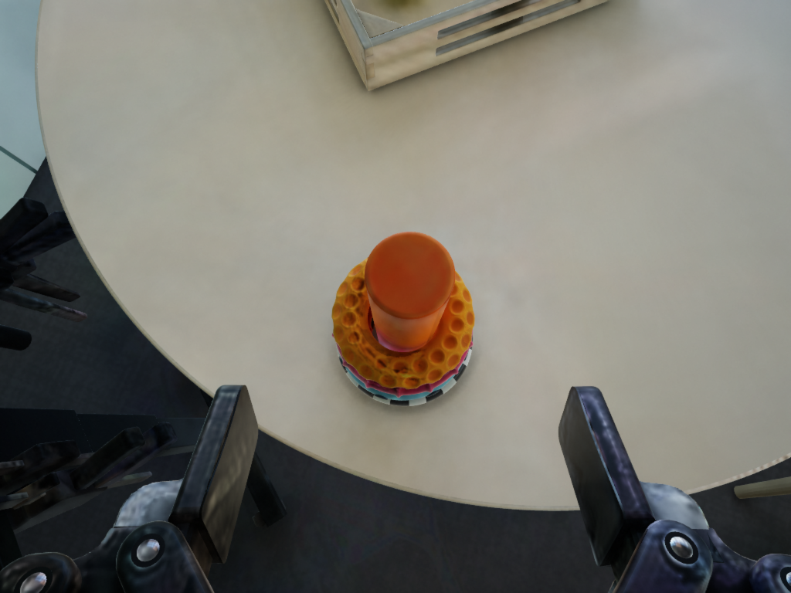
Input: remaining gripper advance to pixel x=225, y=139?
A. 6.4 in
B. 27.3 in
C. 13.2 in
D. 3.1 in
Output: C
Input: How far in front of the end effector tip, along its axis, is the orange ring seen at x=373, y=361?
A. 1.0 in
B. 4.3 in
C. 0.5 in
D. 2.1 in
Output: B
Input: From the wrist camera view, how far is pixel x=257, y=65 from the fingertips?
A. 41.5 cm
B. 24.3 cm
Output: A
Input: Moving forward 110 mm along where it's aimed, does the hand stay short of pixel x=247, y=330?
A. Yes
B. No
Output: A
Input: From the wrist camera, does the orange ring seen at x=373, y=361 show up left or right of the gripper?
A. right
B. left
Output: B
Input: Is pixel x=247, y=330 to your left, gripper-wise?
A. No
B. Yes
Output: B
